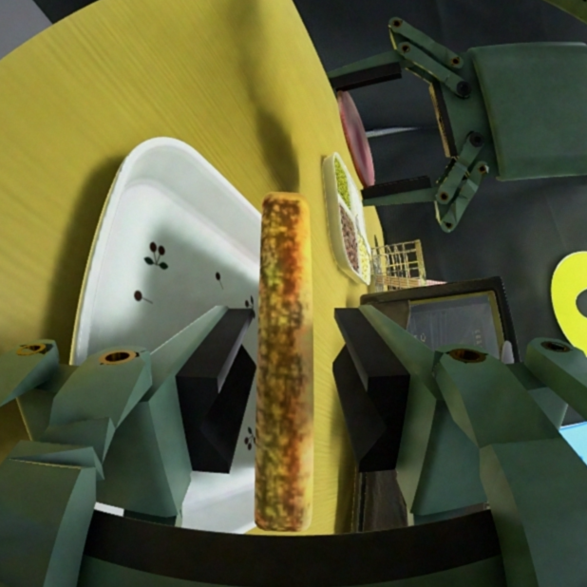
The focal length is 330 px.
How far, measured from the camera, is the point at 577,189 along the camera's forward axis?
70.6 centimetres

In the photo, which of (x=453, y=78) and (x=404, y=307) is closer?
(x=453, y=78)

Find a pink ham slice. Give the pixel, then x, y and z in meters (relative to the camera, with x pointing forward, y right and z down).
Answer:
(351,115), at (0.223, 0.044, -0.136)

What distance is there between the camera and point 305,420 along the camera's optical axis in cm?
8.0

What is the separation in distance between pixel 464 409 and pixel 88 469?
3.8cm

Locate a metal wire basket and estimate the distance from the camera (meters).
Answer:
[374, 285], 0.542 meters

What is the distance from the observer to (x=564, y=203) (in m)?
0.72

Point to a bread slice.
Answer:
[286,460]

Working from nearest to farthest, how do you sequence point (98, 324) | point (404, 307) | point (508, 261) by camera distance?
point (98, 324)
point (404, 307)
point (508, 261)

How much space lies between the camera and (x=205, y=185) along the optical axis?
135 millimetres

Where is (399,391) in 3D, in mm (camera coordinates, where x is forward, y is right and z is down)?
(53, 18, 17)

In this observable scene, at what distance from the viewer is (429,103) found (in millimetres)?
863

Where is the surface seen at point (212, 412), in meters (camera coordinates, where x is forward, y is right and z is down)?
(0.062, -0.016, 0.024)

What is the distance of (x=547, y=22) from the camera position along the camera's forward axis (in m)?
0.48

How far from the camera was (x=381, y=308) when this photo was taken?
0.38 m

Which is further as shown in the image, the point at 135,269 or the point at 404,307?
the point at 404,307

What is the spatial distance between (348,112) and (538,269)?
2.492 ft

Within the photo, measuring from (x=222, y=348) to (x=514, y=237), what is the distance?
37.05 inches

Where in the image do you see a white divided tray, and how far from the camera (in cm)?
(333, 235), 36.4 cm

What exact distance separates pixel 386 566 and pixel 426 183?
222 millimetres

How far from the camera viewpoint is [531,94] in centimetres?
14.3
